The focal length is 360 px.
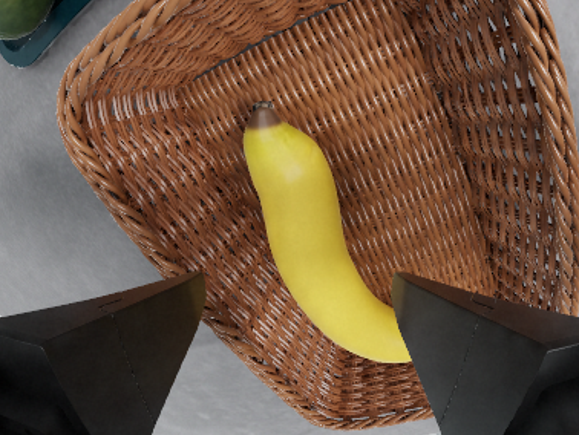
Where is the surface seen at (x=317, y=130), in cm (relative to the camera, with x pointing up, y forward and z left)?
(4.3, 17.4, -1.4)

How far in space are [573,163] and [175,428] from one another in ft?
1.913

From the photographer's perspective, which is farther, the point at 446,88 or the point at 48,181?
the point at 48,181

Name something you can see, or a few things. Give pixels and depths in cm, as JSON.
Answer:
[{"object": "yellow banana", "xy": [276, 176], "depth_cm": 15.2}, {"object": "brown wicker basket", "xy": [412, 147], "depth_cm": 17.5}]

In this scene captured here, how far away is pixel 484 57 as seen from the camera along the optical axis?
0.384 feet

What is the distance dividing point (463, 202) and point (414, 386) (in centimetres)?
14.2

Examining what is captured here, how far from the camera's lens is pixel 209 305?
0.184 metres

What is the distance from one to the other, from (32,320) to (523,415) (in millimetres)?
92

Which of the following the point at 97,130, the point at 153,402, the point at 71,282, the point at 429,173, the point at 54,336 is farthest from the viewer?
the point at 71,282

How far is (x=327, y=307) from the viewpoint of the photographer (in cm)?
18.7

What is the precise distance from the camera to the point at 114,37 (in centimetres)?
11.0

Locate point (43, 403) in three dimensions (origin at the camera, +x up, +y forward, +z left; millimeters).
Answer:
(-35, 51, 46)

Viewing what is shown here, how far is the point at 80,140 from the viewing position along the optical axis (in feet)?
0.468

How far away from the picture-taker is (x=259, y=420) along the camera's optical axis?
0.402 metres

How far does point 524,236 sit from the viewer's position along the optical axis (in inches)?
6.42

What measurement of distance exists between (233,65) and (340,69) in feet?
0.172

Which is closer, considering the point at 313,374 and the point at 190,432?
the point at 313,374

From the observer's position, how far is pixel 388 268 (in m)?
0.218
